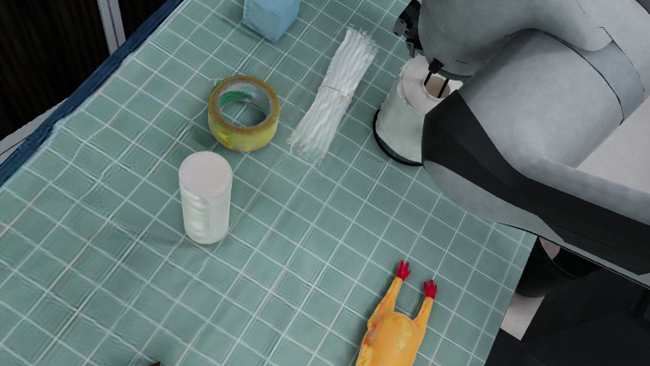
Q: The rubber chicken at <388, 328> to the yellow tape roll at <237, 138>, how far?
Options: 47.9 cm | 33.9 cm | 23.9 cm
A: 33.9 cm
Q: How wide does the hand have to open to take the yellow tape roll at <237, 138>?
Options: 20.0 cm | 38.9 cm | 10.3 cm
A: 10.3 cm
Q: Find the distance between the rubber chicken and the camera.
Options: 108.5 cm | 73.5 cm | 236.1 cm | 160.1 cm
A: 73.5 cm
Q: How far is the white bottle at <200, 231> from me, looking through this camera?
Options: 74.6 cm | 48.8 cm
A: 74.6 cm
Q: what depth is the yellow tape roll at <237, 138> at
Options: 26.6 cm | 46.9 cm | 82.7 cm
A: 82.7 cm
